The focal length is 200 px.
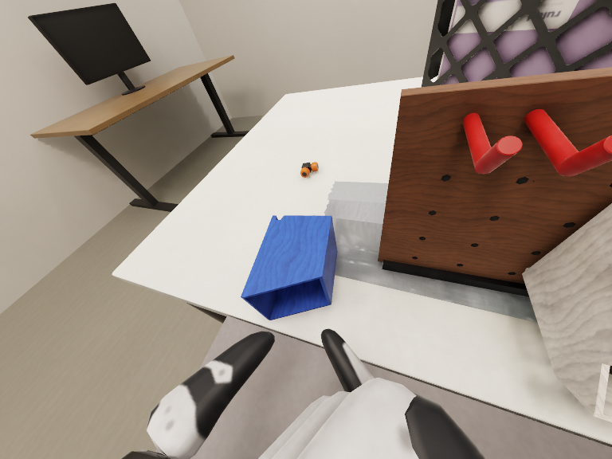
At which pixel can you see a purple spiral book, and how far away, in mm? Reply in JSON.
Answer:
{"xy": [576, 43], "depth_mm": 234}

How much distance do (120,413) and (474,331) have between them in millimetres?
1333

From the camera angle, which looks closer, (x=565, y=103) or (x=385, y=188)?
(x=565, y=103)

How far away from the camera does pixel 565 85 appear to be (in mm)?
89

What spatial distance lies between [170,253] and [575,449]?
467 mm

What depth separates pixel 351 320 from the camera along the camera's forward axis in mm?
214

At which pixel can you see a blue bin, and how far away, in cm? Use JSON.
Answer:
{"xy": [290, 268], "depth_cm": 18.5}

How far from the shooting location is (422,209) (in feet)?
0.536

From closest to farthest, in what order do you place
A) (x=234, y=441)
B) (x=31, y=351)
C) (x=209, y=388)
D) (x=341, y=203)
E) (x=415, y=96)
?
(x=209, y=388), (x=415, y=96), (x=234, y=441), (x=341, y=203), (x=31, y=351)

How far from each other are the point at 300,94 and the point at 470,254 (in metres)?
0.772

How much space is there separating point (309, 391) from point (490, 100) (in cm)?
24.4

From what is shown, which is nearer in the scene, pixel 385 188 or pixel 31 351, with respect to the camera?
pixel 385 188

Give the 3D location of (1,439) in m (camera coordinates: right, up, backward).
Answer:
(-1.324, -0.912, -0.875)

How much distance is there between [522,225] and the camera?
0.146 metres

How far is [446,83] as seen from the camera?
0.353 m

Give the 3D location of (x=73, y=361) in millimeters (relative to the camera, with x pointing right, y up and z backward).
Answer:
(-1198, -680, -1039)

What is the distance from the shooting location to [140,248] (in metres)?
0.359

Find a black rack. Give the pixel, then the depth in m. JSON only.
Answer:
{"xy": [441, 29], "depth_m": 0.331}

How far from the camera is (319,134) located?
19.83 inches

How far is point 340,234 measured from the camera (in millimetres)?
289
